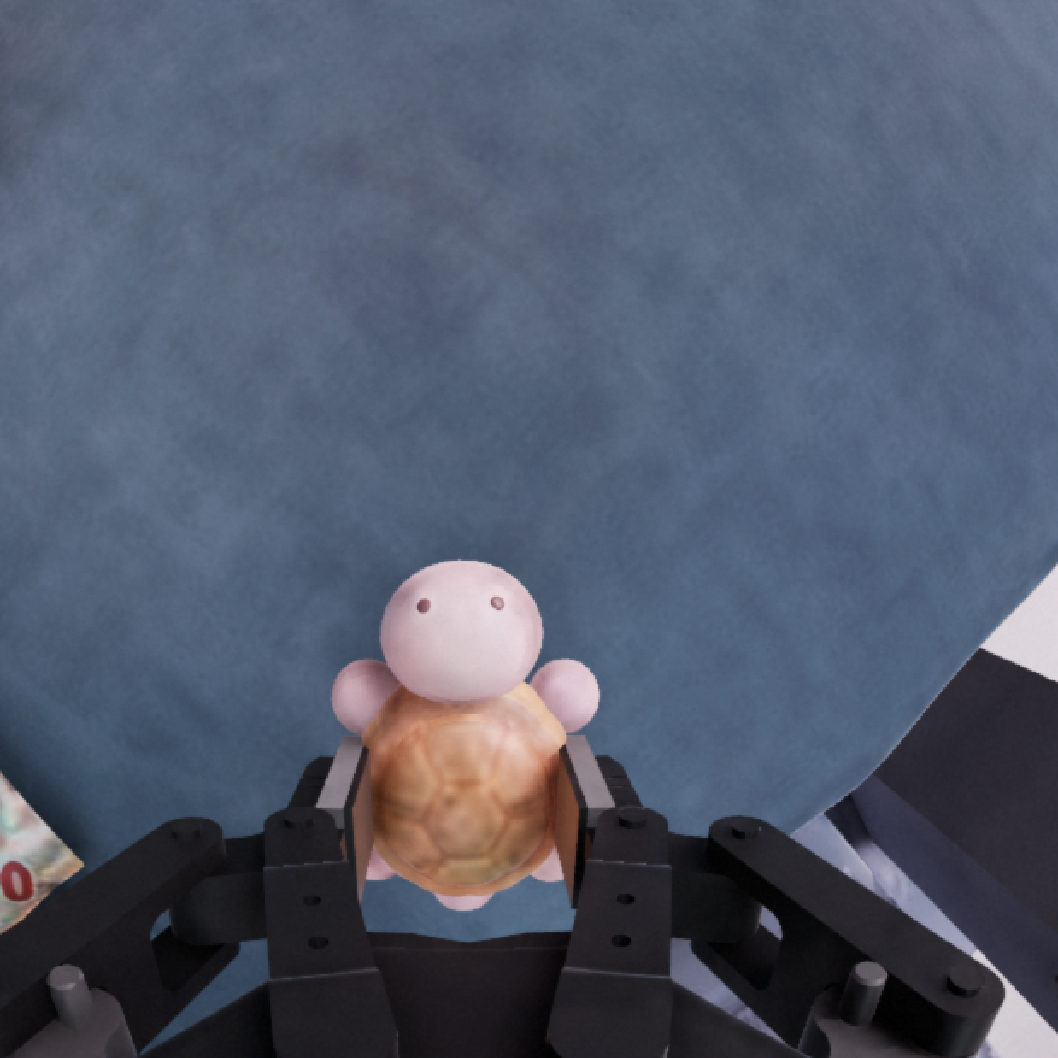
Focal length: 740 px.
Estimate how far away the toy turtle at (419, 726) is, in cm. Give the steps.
Physical size ≈ 4.9 cm
Endpoints: (333, 709), (558, 754)
Apparent size = √((558 - 333)² + (754 - 709)²) = 229 px
Distance from the camera = focal length × physical size / apparent size = 740 × 4.9 / 229 = 15.8 cm
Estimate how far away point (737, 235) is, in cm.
18.6
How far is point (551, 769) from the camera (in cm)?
15.0
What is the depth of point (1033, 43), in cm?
16.9
